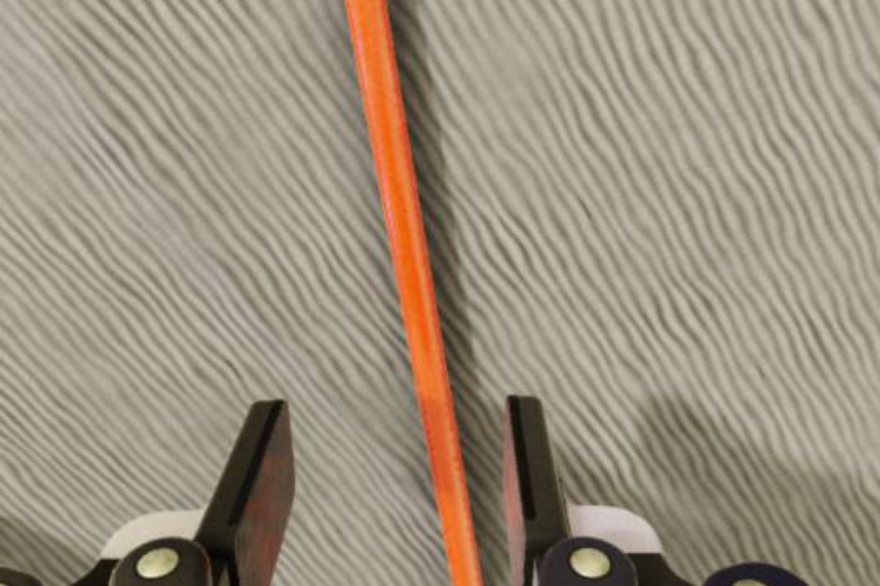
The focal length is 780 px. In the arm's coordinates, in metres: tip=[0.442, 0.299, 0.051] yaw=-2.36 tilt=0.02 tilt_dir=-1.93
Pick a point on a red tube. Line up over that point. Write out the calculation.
Red tube: at (376, 60)
Going straight down, the gripper lands at: (404, 349)
Error right in the picture ≈ -0.004 m
Error up in the picture ≈ 0.066 m
Picture right, in the arm's axes = (cos(yaw), sin(yaw)) = (cos(-2.36), sin(-2.36)) = (-0.710, -0.704)
Picture up, in the arm's axes = (-sin(yaw), cos(yaw)) = (0.704, -0.710)
Move = error right × picture right + error up × picture up = -0.004 × (-0.710, -0.704) + 0.066 × (0.704, -0.710) = (0.049, -0.044) m
Target = tip + move = (0.442, 0.299) + (0.049, -0.044) = (0.491, 0.255) m
Distance to move = √(0.049² + (-0.044)²) = 0.066 m
Lined up before moving (within 0.02 m)? 0.066 ≥ 0.02, so no
